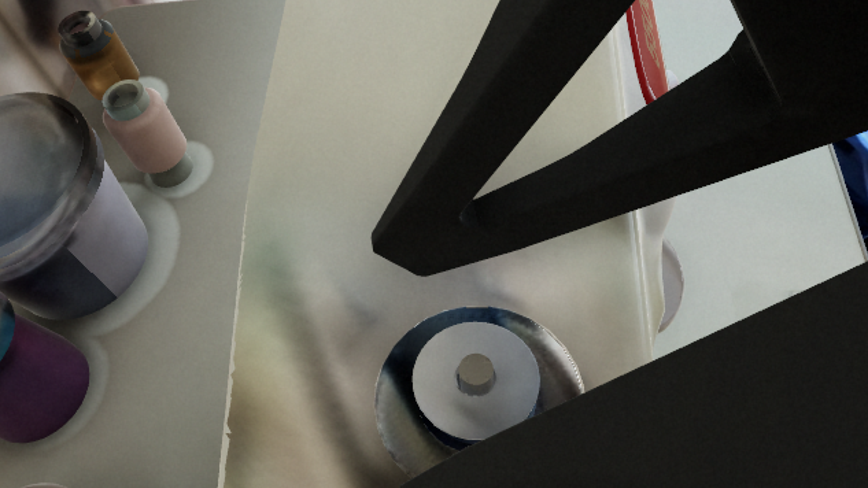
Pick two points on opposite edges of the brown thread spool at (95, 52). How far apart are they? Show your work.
Actual size ≈ 3.9 cm
Opposite edges: (71, 67), (119, 38)
Apparent size = √((119 - 71)² + (67 - 38)²) = 56 px
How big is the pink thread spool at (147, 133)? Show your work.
Actual size ≈ 7.5 cm
Opposite edges: (114, 83), (180, 183)
Apparent size = √((180 - 114)² + (183 - 83)²) = 120 px
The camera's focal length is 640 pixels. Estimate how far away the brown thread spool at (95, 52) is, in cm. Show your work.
Depth = focal length × actual size / apparent size = 640 × 3.9 / 56 = 44.6 cm
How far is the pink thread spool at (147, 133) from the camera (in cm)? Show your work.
Depth = focal length × actual size / apparent size = 640 × 7.5 / 120 = 40.0 cm
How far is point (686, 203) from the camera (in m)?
0.38
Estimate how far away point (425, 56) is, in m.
0.16
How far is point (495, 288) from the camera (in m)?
0.12
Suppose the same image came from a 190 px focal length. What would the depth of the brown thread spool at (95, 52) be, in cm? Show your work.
Depth = focal length × actual size / apparent size = 190 × 3.9 / 56 = 13.2 cm
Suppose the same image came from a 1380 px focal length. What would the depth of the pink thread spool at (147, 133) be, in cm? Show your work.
Depth = focal length × actual size / apparent size = 1380 × 7.5 / 120 = 86.2 cm
